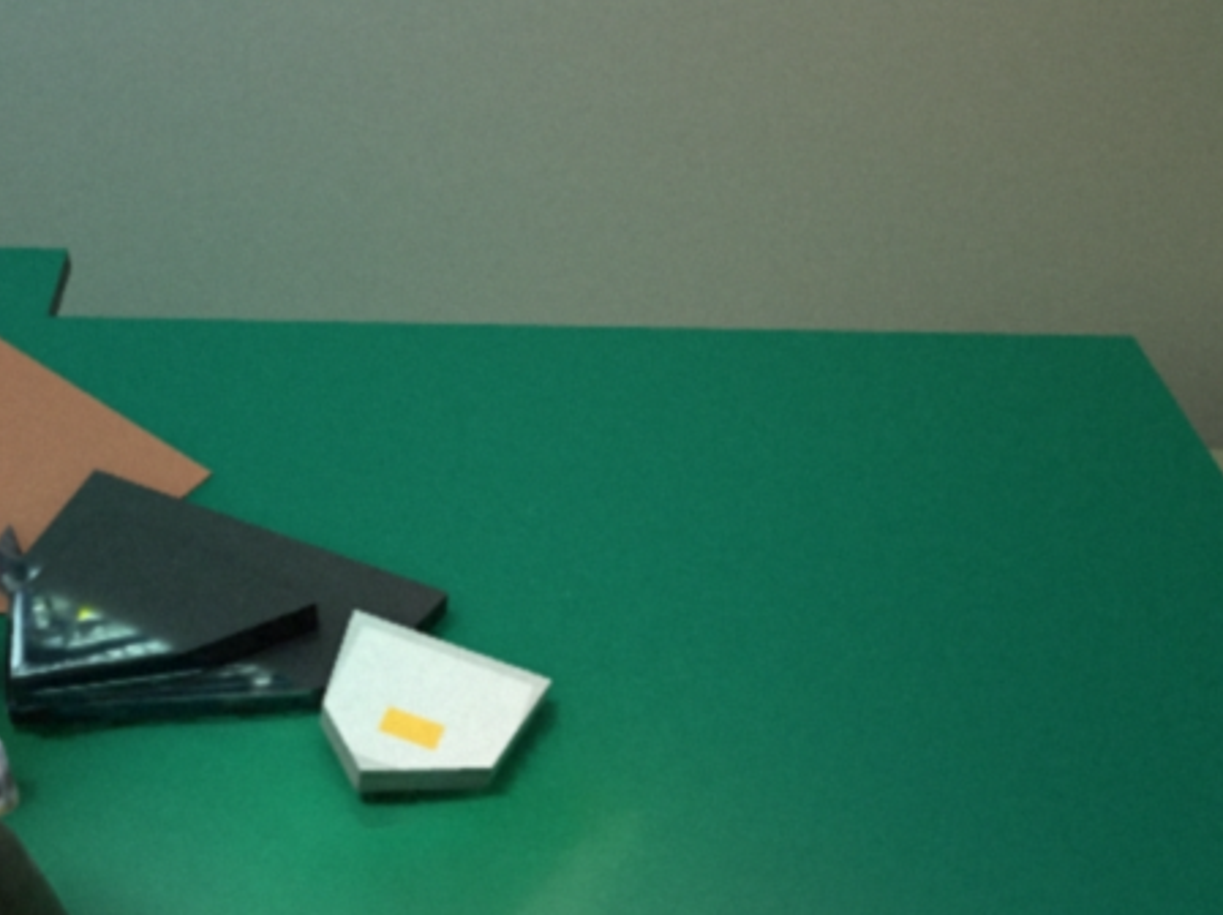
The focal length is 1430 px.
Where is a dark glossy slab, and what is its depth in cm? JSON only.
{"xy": [140, 605], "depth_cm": 83.3}
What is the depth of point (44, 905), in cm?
42.4
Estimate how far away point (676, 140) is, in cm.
192.7
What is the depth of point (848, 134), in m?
1.947
